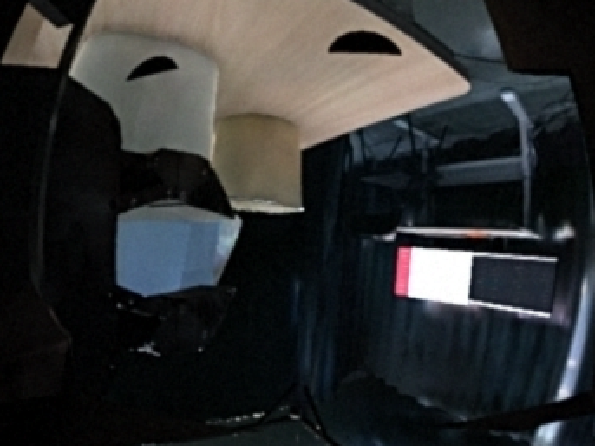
Between pixel (285, 196) and pixel (205, 61), my fingertips are closest to pixel (205, 61).
Going by the hand-eye camera, the hand must shift toward the beige strainer bucket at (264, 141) up.
Right now, pixel (200, 92) is 15 cm from the gripper tips.
Only counting the approach direction, the beige strainer bucket is forward of the fingertip plane by 19 cm.
